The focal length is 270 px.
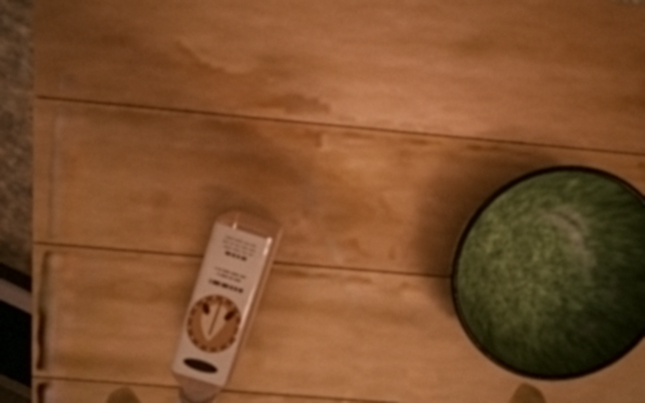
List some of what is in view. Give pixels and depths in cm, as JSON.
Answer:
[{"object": "green bowl", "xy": [566, 303], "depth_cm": 28.6}, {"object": "bottle", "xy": [255, 243], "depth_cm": 23.1}]

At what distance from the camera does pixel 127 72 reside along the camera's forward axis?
272 millimetres

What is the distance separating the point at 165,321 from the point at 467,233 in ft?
1.054

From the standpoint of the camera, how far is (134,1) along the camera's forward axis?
10.49 inches

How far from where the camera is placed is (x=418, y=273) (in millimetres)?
294

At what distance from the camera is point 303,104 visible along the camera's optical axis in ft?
0.909

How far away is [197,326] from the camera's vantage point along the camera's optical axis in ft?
0.774

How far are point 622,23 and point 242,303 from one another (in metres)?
0.465

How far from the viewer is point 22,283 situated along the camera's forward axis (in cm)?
74.2

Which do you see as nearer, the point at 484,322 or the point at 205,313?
the point at 205,313

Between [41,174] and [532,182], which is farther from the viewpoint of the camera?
[41,174]

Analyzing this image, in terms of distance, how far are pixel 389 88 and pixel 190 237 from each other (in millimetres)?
260

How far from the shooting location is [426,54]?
27.5 cm

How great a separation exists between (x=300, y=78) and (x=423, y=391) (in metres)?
0.369

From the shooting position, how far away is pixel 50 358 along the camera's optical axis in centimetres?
29.5

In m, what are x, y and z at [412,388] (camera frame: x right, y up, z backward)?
(0.102, -0.211, -0.304)

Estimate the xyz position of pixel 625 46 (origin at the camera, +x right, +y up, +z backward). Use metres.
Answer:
(0.312, 0.159, -0.277)
